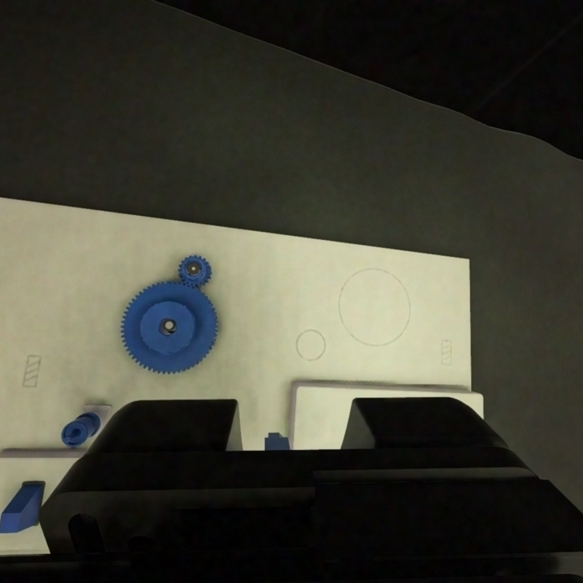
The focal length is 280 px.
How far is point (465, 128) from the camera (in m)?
0.26
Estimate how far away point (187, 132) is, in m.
0.22
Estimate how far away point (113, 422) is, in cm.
4.2
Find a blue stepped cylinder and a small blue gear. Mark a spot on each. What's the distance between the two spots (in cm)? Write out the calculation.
Blue stepped cylinder: pixel (77, 430), depth ~ 15.7 cm
Small blue gear: pixel (184, 265), depth ~ 18.3 cm
Gap across the image ~ 10.9 cm
Depth gap = 18.3 - 15.7 = 2.6 cm
Distance = sqrt(gap across the image**2 + depth gap**2) = sqrt(10.9**2 + 2.6**2) = 11.2 cm
